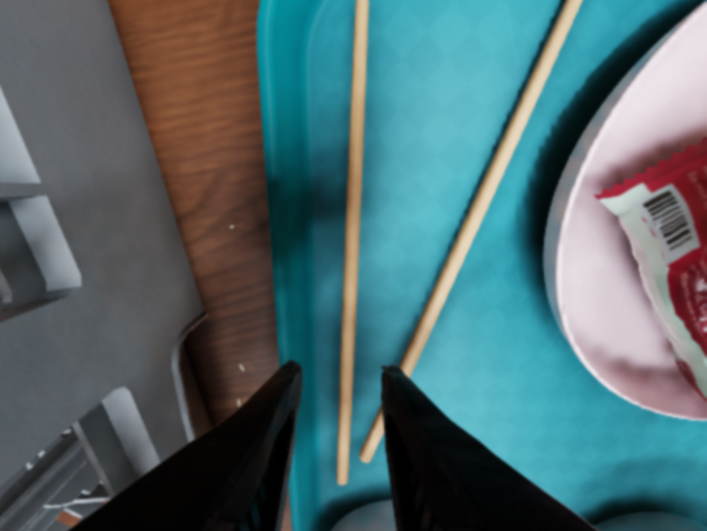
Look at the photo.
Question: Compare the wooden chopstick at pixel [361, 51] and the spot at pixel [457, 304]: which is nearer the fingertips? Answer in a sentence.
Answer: It would be the spot at pixel [457, 304].

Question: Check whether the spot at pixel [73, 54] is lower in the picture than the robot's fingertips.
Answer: No.

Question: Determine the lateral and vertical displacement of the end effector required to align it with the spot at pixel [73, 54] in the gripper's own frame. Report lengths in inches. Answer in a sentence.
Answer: Move 3.5 inches left and 4.0 inches up to align with the spot at pixel [73, 54].

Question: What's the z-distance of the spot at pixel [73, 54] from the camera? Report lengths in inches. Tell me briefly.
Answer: 3.6 inches.

